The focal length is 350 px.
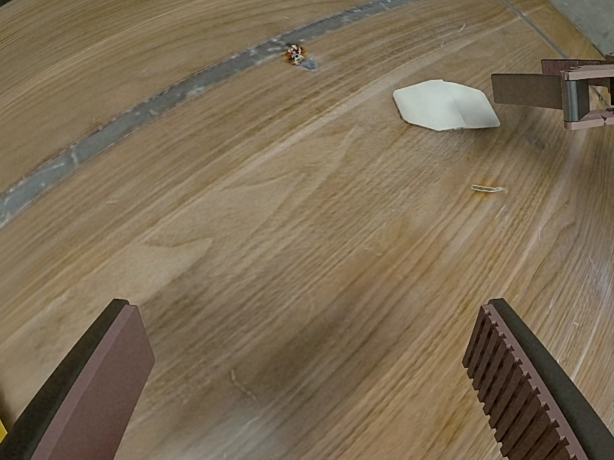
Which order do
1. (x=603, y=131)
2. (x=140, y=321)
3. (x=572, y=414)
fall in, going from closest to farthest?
(x=572, y=414) < (x=140, y=321) < (x=603, y=131)

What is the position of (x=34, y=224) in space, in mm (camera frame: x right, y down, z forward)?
(-166, -1, 169)

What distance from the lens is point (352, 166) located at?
228 mm

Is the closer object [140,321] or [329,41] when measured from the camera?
[140,321]

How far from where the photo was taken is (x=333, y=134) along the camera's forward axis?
235 mm

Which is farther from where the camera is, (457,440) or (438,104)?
(438,104)

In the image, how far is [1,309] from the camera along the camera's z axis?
0.147 m

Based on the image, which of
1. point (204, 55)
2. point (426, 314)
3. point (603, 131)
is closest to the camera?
point (426, 314)

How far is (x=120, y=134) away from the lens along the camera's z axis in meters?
0.202

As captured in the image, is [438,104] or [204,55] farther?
[438,104]

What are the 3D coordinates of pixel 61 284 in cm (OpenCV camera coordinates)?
(-13.7, 3.3, 16.3)

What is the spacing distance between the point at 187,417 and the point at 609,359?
1.113 ft

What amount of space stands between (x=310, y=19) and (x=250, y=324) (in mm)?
261

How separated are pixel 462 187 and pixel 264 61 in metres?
0.179

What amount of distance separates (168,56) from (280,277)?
0.613ft

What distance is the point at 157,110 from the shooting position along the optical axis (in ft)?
0.699

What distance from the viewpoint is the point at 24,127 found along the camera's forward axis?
187mm

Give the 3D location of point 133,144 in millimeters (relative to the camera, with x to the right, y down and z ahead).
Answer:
(-111, -53, 201)

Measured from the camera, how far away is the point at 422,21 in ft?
1.044

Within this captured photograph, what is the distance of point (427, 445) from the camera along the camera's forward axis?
17.3 centimetres

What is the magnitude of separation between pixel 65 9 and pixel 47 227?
22.9 centimetres

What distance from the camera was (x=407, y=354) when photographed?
0.191 m

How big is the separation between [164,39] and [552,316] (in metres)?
0.377
